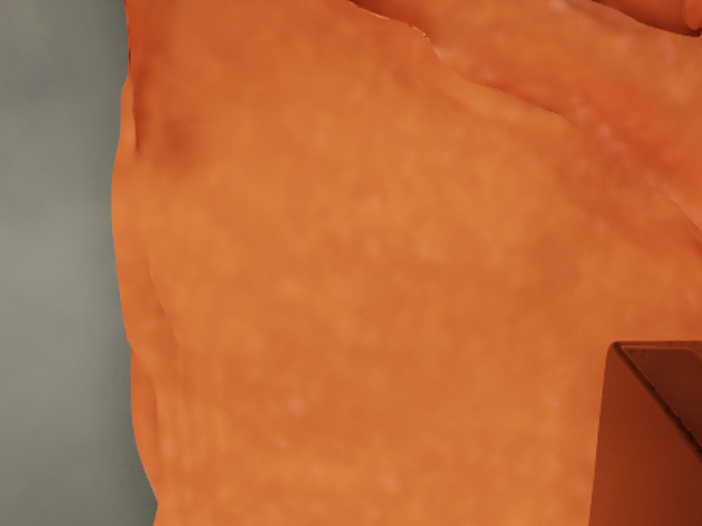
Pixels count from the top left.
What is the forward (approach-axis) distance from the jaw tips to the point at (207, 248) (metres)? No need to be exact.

I'd say 0.03 m.

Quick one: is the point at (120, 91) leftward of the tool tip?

yes

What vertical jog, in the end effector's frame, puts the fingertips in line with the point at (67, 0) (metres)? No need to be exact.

Move 0.03 m up.

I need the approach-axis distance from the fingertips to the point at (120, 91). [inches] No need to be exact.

Around 2 in to go.

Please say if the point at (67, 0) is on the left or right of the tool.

Left, judging by the image.

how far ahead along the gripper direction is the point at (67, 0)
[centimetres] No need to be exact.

6 cm ahead.

